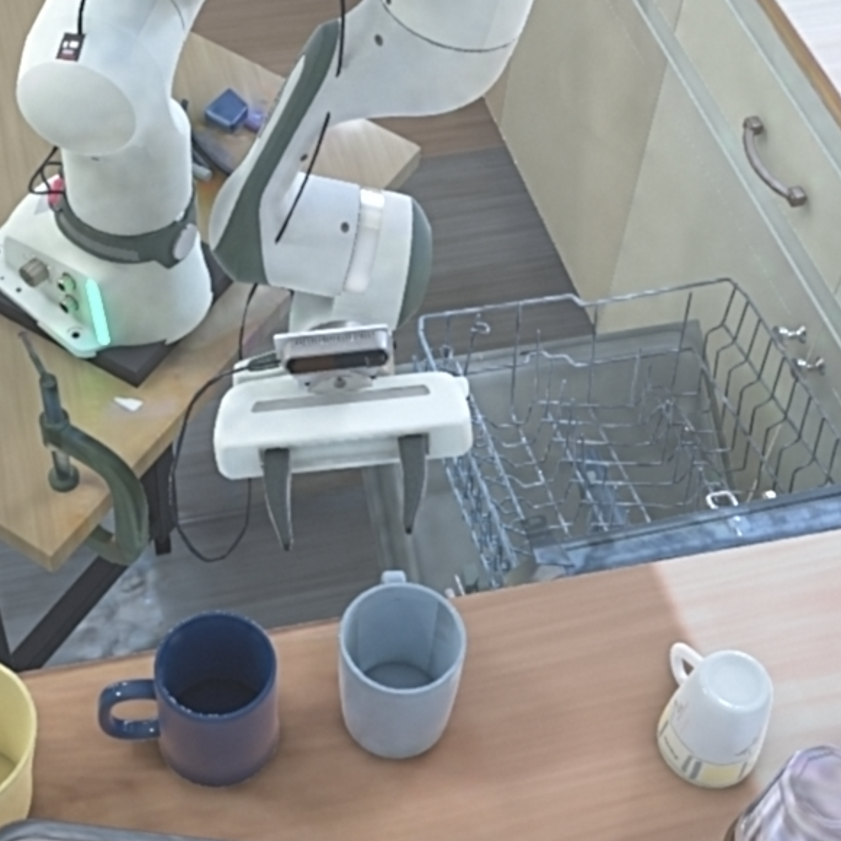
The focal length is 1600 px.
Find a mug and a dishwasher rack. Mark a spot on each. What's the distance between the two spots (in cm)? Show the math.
Mug: at (399, 641), depth ≈ 114.0 cm
Dishwasher rack: at (596, 495), depth ≈ 170.5 cm
Difference in the image plane ≈ 21.4 cm
Depth difference = 170.5 − 114.0 = 56.5 cm
Distance = √(difference in the image plane² + depth difference²) = √(21.4² + 56.5²) = 60.4 cm
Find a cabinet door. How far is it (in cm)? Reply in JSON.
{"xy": [582, 99], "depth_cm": 233.5}
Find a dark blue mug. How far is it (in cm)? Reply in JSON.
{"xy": [209, 670], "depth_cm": 112.3}
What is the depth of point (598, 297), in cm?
242.2
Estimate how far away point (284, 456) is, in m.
1.24
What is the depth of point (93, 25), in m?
1.20
